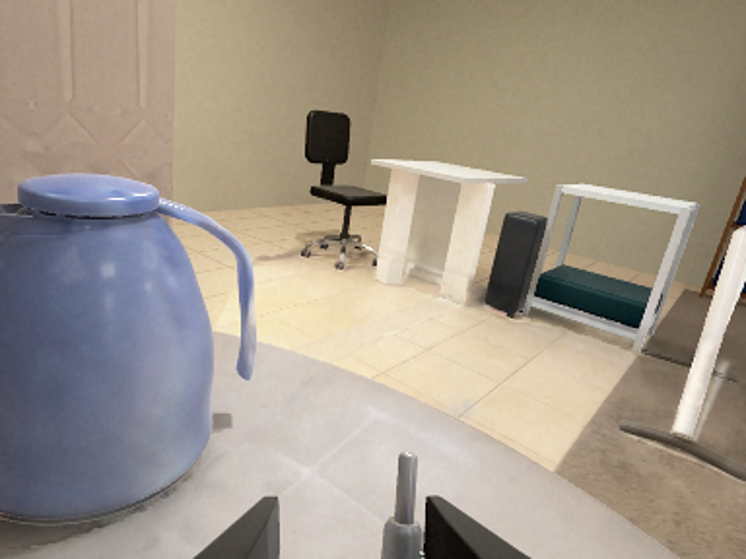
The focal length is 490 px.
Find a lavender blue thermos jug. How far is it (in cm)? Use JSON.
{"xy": [82, 367], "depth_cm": 23.4}
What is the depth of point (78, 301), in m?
0.233
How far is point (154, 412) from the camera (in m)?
0.258
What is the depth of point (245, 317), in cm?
33.2
